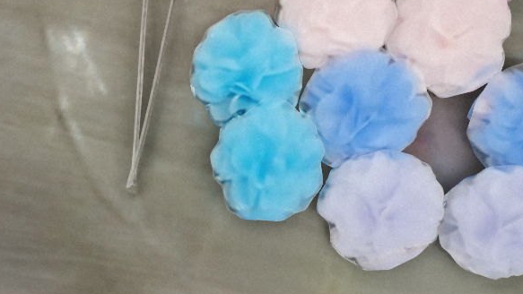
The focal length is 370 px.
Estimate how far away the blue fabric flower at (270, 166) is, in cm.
15.7
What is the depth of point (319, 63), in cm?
16.8
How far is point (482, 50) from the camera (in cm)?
15.5
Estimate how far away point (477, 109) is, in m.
0.16
